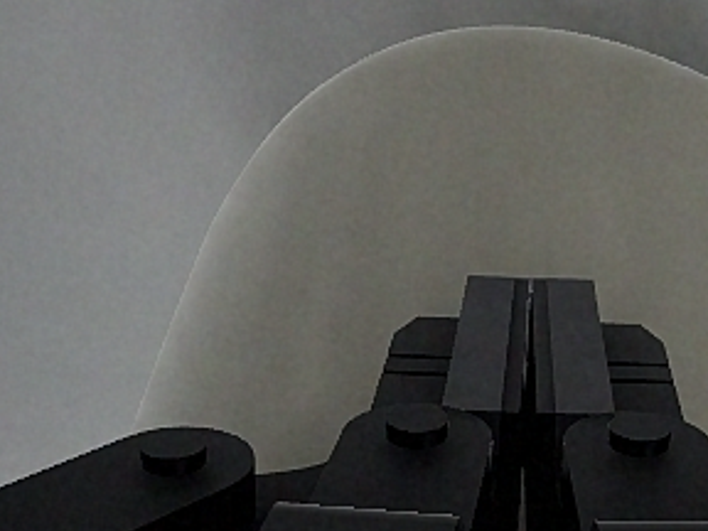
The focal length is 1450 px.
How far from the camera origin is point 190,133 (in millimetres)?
303

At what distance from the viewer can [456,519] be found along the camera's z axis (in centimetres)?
9.3

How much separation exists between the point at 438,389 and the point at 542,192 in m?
0.066

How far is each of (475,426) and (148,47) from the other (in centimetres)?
18.7

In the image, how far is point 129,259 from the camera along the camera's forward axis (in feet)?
1.083

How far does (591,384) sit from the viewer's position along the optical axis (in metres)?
0.127

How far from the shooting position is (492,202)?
0.639 feet

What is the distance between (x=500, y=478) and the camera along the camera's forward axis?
12.4 centimetres

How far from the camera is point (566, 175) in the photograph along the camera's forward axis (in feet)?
0.655

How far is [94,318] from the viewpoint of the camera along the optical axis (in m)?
0.345

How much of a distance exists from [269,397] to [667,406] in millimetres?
63

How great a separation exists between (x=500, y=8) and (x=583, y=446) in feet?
0.559

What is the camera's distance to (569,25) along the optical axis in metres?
0.272

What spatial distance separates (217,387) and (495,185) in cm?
4.6

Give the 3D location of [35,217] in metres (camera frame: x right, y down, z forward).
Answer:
(-0.069, -0.011, 0.324)

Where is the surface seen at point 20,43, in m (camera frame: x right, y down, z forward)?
(-0.065, -0.044, 0.292)

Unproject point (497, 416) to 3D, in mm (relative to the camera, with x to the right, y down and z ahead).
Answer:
(12, 13, 122)
